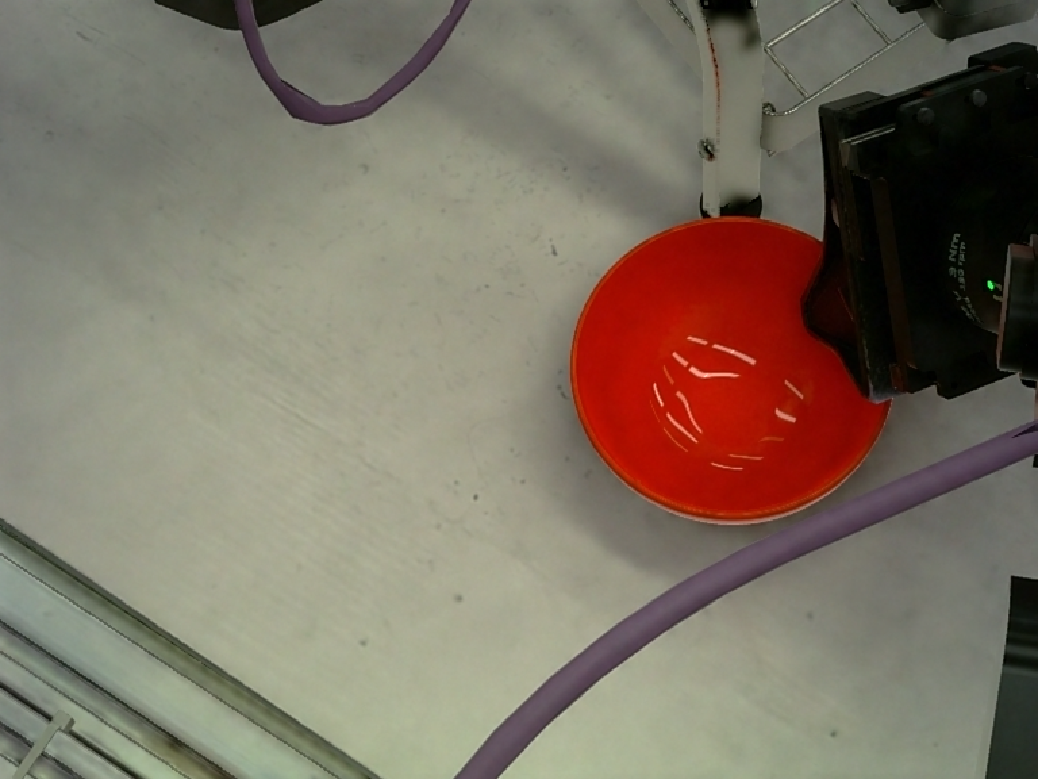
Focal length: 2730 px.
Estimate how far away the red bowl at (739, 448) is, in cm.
100.9
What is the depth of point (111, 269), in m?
1.047
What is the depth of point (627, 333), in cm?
99.2
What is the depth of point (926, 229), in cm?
86.9
